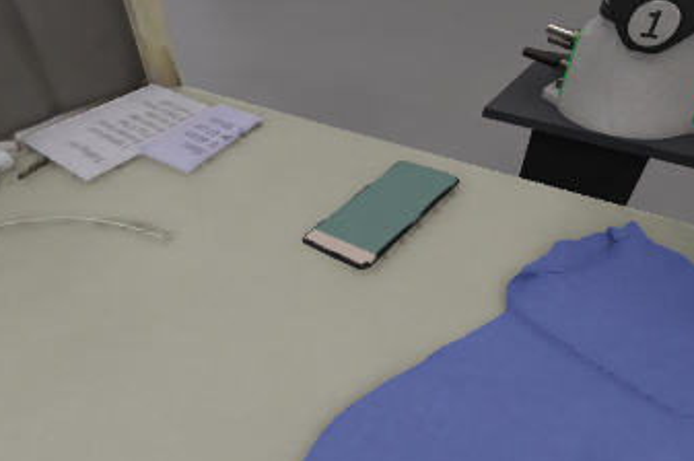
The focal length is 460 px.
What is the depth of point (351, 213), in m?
0.451
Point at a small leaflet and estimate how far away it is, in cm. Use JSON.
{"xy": [192, 143], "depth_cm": 57.1}
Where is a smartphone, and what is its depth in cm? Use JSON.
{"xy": [369, 223], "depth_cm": 43.7}
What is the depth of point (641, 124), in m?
0.497
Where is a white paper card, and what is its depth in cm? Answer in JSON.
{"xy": [85, 157], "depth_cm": 55.1}
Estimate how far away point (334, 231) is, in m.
0.432
